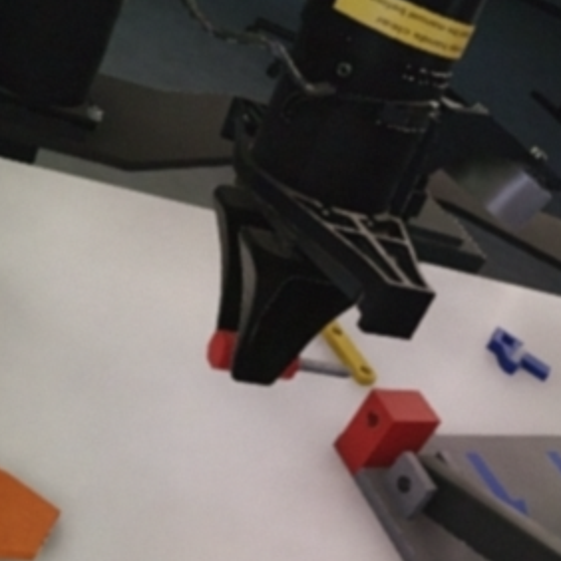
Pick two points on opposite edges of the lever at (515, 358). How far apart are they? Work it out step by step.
Actual size: about 4.3 cm
Edges: (491, 336), (536, 377)
Apparent size = sqrt((536 - 491)^2 + (377 - 336)^2) = 61 px
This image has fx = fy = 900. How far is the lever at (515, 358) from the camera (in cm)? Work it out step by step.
Depth = focal length * actual size / apparent size = 900 * 4.3 / 61 = 63.4 cm
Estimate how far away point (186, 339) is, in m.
0.471
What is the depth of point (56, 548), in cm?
33.2
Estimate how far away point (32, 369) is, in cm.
40.0
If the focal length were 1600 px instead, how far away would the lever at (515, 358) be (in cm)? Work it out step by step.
Depth = focal length * actual size / apparent size = 1600 * 4.3 / 61 = 112.8 cm
